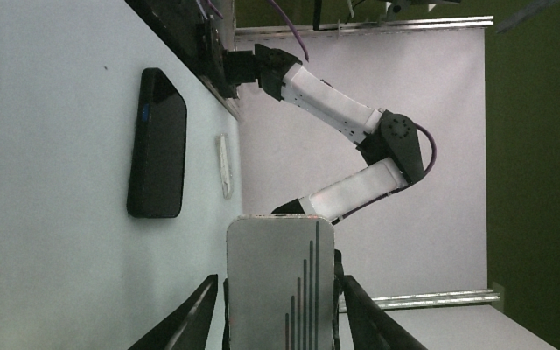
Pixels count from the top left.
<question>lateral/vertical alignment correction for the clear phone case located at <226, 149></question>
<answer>Left: 134 mm, up: 115 mm.</answer>
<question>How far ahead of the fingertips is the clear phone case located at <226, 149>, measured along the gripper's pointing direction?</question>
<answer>365 mm.</answer>
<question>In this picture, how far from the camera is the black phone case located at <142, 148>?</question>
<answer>172 mm.</answer>
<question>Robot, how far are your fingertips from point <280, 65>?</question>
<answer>388 mm.</answer>
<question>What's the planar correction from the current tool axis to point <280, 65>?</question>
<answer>Right: 2 mm, up: 275 mm.</answer>
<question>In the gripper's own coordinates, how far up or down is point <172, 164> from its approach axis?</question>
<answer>Up: 88 mm.</answer>
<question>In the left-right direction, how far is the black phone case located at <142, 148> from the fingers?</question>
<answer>Left: 121 mm.</answer>
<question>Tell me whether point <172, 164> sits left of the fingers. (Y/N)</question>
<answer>Y.</answer>
